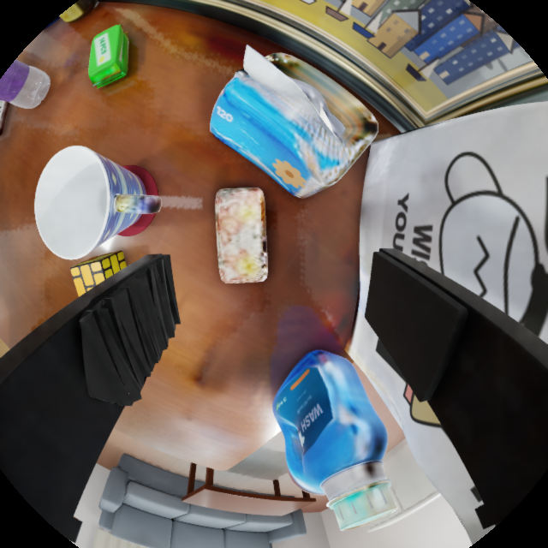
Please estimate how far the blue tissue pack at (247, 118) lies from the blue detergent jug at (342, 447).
~30.9 cm
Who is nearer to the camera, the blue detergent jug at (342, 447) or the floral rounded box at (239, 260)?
the blue detergent jug
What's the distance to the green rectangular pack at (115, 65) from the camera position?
~14.8 cm
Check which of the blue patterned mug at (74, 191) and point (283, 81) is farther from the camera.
the blue patterned mug at (74, 191)
